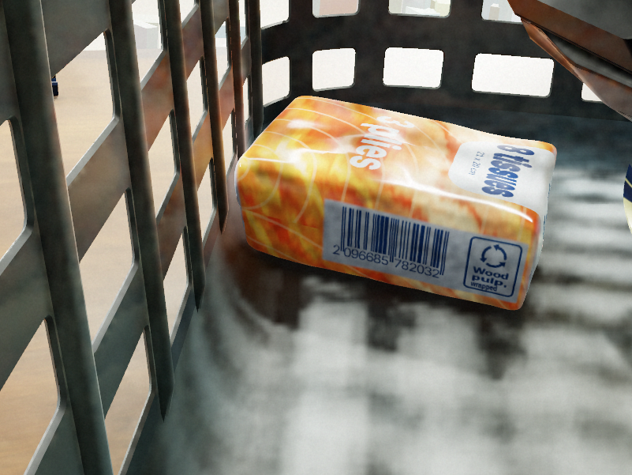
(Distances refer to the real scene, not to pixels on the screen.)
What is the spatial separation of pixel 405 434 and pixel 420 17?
0.547ft

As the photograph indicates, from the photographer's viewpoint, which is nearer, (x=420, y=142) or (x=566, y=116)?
(x=420, y=142)

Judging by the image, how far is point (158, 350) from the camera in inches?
5.98

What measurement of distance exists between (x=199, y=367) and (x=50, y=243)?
82 millimetres

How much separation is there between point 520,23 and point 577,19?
19.5 cm

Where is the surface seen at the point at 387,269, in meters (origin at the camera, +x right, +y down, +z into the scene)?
(0.017, 0.007, 0.227)

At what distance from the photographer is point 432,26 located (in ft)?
1.02

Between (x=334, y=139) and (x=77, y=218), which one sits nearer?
(x=77, y=218)

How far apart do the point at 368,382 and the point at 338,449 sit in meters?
0.02

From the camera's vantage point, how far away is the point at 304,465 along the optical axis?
17.1 centimetres

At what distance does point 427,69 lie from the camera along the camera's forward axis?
1.700ft

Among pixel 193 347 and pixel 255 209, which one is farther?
pixel 255 209

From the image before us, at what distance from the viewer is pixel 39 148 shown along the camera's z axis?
0.10 m

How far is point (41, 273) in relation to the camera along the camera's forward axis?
0.10 m

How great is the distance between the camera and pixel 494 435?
0.18 metres

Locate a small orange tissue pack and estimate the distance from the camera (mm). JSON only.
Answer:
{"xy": [387, 230], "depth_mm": 222}

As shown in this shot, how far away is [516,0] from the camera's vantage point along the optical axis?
141 millimetres

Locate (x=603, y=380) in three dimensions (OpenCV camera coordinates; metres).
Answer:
(0.060, 0.030, 0.205)
